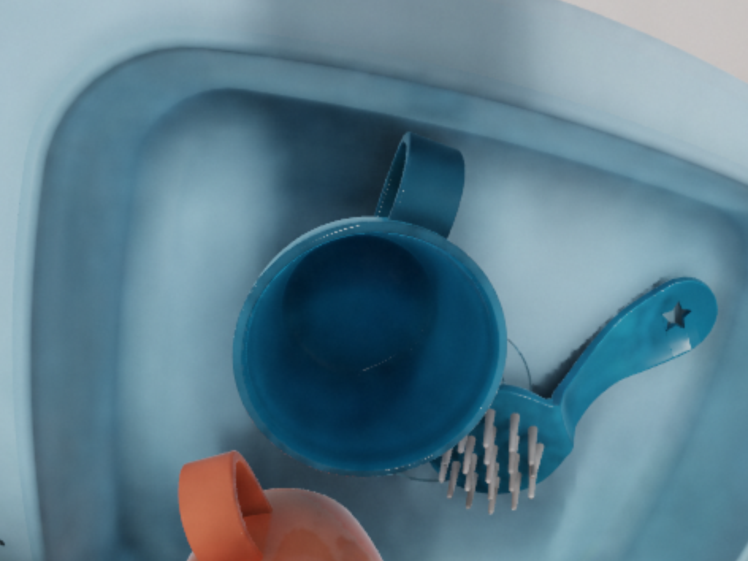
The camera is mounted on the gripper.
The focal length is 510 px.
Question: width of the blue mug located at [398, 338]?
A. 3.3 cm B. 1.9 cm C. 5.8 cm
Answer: C

